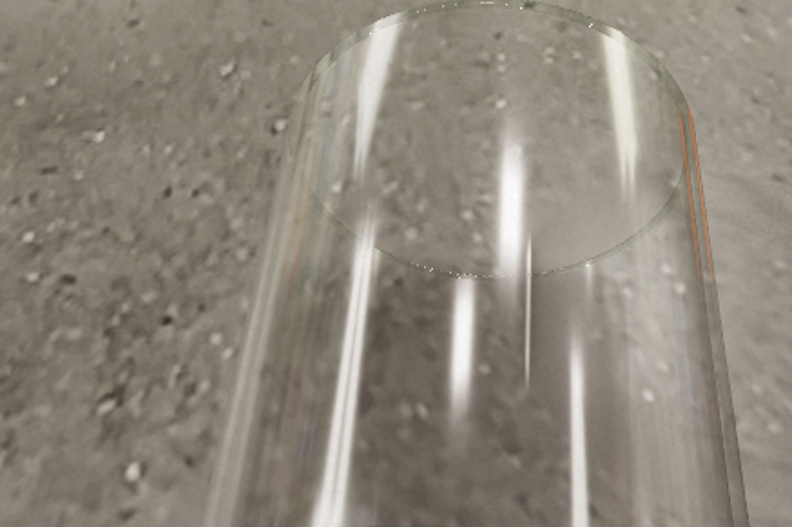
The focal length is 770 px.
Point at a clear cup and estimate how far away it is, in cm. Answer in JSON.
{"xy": [531, 306], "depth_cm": 9.2}
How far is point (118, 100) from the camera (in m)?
0.237
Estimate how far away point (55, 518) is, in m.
0.155
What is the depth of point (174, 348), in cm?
18.0
